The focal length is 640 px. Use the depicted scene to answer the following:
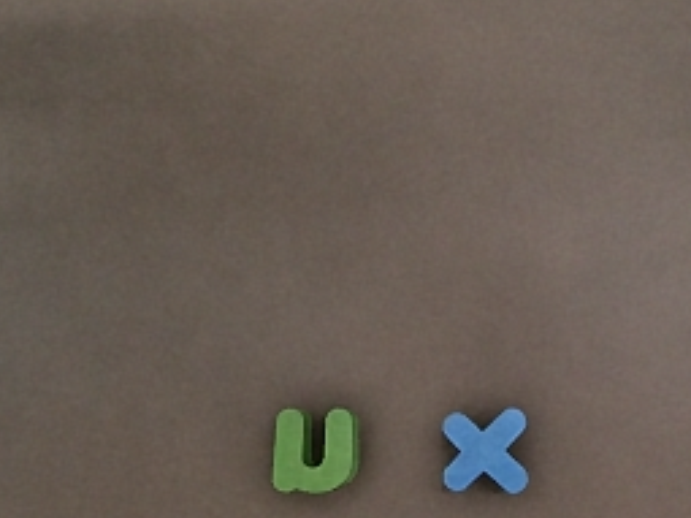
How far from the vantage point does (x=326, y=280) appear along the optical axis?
21.2 cm

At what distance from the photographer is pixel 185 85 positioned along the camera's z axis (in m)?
0.245

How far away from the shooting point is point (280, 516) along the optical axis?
0.640ft

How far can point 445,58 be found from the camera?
223 millimetres

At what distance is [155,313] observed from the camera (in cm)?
22.4

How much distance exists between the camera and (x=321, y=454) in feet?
0.646

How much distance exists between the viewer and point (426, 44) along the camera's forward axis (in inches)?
8.92

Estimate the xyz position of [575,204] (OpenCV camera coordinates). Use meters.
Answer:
(0.074, -0.018, 0.197)

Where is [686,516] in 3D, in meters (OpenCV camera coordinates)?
(0.099, 0.075, 0.161)

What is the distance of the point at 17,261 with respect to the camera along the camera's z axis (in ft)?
0.794

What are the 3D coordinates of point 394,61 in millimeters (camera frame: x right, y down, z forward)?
(20, -64, 228)

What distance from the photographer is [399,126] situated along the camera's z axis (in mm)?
221
